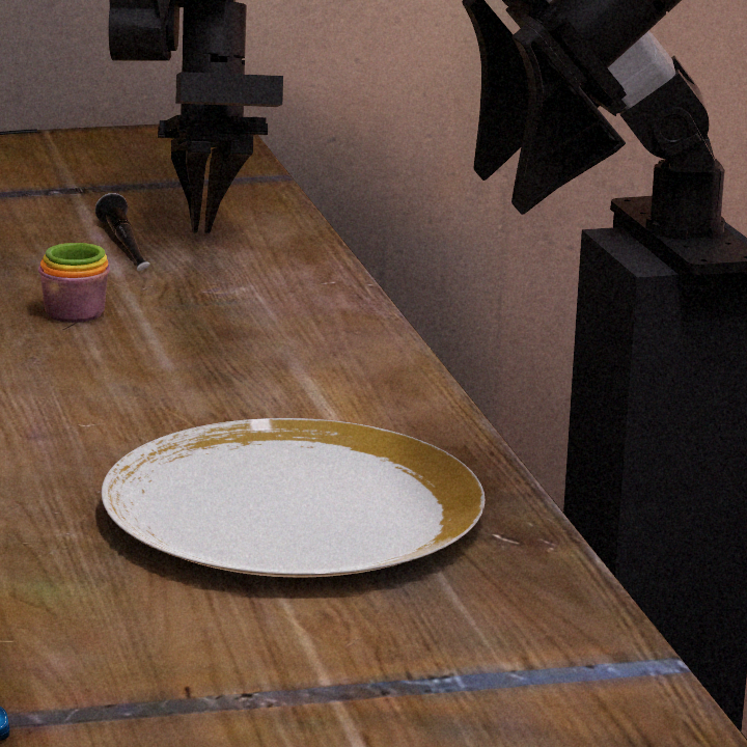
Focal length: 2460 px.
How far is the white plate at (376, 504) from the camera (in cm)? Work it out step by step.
True size: about 26.2 cm
Edge pixels: (101, 497), (484, 497)
Size in the image = 484 - 101 = 383 px
Distance = focal length * true size / size in the image = 2460 * 26.2 / 383 = 168.3 cm
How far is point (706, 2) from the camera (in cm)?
267.7
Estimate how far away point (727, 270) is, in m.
2.139
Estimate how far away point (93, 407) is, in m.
1.879
